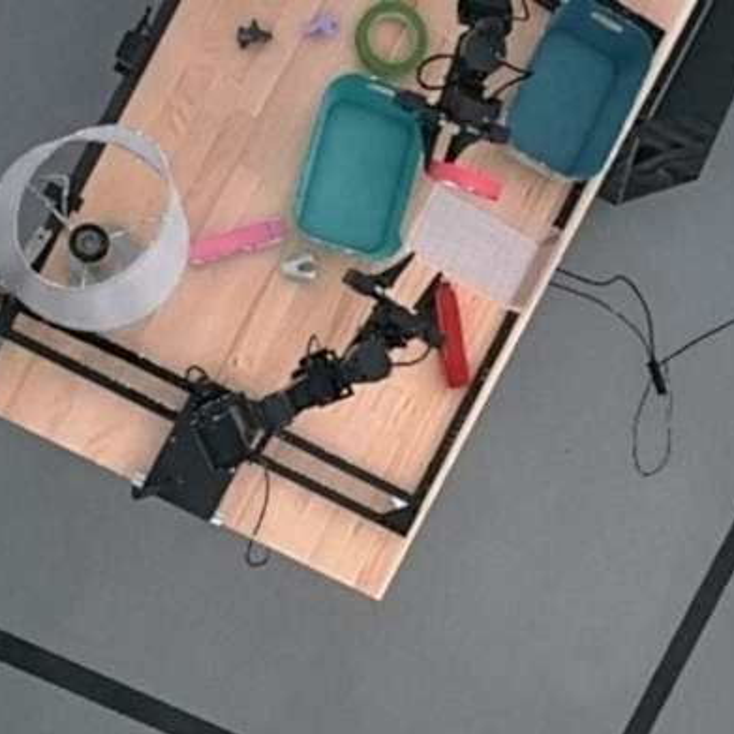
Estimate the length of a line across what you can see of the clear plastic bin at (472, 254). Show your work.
True size: about 24.8 cm
Opposite edges: (420, 205), (549, 278)
Size in pixels = sqrt((549 - 420)^2 + (278 - 205)^2) = 148 px
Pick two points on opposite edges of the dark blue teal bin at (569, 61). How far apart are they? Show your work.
True size: about 28.4 cm
Opposite edges: (540, 172), (614, 13)
Size in pixels = sqrt((614 - 540)^2 + (172 - 13)^2) = 175 px
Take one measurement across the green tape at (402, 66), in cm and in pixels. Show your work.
True size: about 12.4 cm
Opposite edges: (365, 65), (417, 13)
Size in pixels = sqrt((417 - 365)^2 + (65 - 13)^2) = 74 px
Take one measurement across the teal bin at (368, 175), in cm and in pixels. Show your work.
True size: about 28.6 cm
Opposite edges: (342, 251), (384, 81)
Size in pixels = sqrt((384 - 342)^2 + (251 - 81)^2) = 175 px
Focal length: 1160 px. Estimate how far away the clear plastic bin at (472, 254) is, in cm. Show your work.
Depth = focal length * true size / size in pixels = 1160 * 24.8 / 148 = 194.4 cm
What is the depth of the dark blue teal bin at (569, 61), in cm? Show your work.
Depth = focal length * true size / size in pixels = 1160 * 28.4 / 175 = 188.3 cm
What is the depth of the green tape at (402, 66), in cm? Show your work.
Depth = focal length * true size / size in pixels = 1160 * 12.4 / 74 = 194.4 cm
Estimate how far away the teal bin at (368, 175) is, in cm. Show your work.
Depth = focal length * true size / size in pixels = 1160 * 28.6 / 175 = 189.6 cm
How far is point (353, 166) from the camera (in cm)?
195.1
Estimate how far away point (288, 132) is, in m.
1.926
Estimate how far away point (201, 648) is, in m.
2.821
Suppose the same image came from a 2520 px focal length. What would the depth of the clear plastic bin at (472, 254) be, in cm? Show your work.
Depth = focal length * true size / size in pixels = 2520 * 24.8 / 148 = 422.3 cm
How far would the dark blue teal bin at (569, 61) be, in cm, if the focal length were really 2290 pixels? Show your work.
Depth = focal length * true size / size in pixels = 2290 * 28.4 / 175 = 371.6 cm
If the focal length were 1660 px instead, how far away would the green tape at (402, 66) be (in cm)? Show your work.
Depth = focal length * true size / size in pixels = 1660 * 12.4 / 74 = 278.2 cm
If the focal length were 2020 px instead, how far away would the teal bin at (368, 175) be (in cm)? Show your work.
Depth = focal length * true size / size in pixels = 2020 * 28.6 / 175 = 330.1 cm
